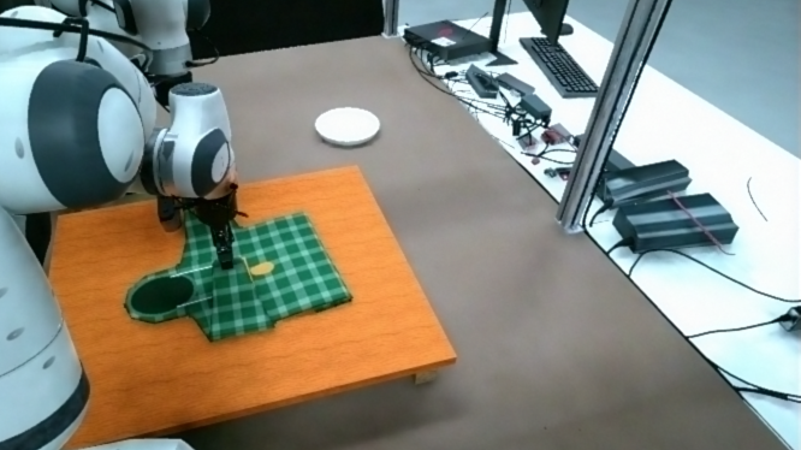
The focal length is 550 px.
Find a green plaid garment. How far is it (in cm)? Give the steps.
Position in the image: (229, 298)
Edges: (150, 274), (342, 279)
Size in pixels = √((342 − 150)² + (279 − 274)²) = 192 px
Actual size ≈ 37.5 cm
Distance from the camera = focal length × actual size ÷ size in pixels = 550 × 37.5 ÷ 192 = 107.4 cm
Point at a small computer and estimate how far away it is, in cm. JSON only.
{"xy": [444, 40], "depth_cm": 195.7}
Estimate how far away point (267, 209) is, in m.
1.22
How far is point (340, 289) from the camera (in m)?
1.02
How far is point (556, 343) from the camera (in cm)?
105.2
